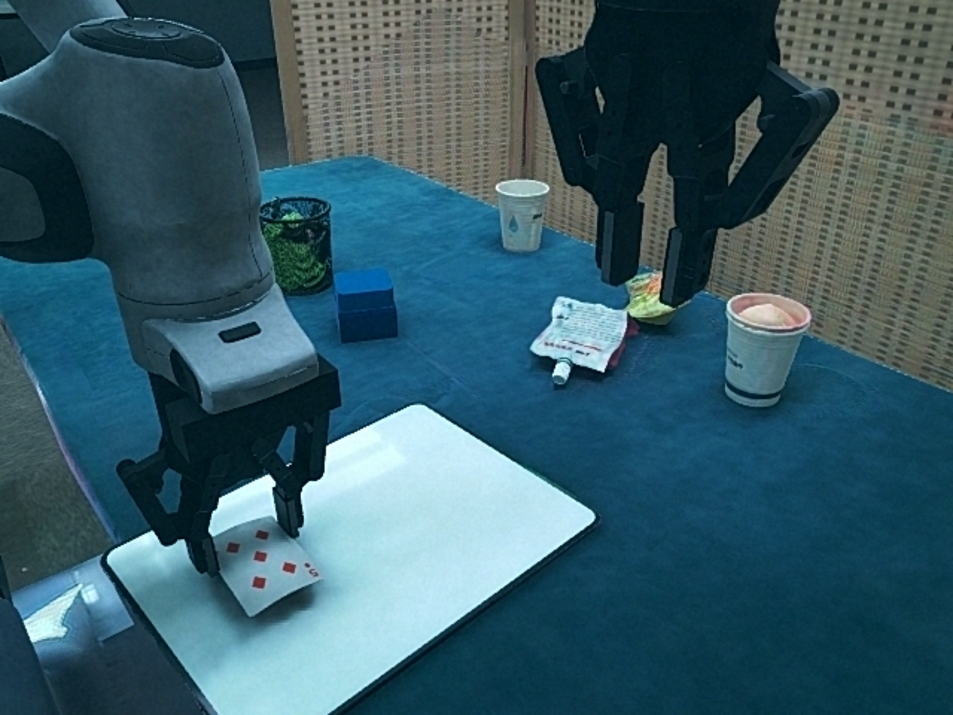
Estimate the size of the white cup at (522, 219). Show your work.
Physical size ≈ 10.4 cm
Endpoints: (522, 180), (522, 252)
Size in the image = 252 - 180 = 72 px
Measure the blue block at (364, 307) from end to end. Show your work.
Physical size ≈ 8.2 cm
Endpoints: (360, 269), (369, 339)
Size in the image = √((369 - 360)² + (339 - 269)²) = 71 px
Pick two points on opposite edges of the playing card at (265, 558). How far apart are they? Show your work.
Physical size ≈ 5.4 cm
Endpoints: (224, 580), (296, 543)
Size in the image = √((296 - 224)² + (580 - 543)²) = 81 px
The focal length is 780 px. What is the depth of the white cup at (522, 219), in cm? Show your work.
Distance = focal length · physical size / size in the image = 780 · 10.4 / 72 = 112.7 cm
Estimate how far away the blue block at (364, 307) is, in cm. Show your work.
Distance = focal length · physical size / size in the image = 780 · 8.2 / 71 = 90.1 cm
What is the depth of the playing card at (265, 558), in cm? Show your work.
Distance = focal length · physical size / size in the image = 780 · 5.4 / 81 = 52.0 cm
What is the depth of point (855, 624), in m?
0.522
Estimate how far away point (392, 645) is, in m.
0.502
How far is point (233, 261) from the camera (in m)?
0.421
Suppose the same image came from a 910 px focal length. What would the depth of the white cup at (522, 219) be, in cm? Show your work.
Distance = focal length · physical size / size in the image = 910 · 10.4 / 72 = 131.4 cm
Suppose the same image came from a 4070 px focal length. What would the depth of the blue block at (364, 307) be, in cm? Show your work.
Distance = focal length · physical size / size in the image = 4070 · 8.2 / 71 = 470.1 cm
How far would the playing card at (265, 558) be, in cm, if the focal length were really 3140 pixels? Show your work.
Distance = focal length · physical size / size in the image = 3140 · 5.4 / 81 = 209.3 cm
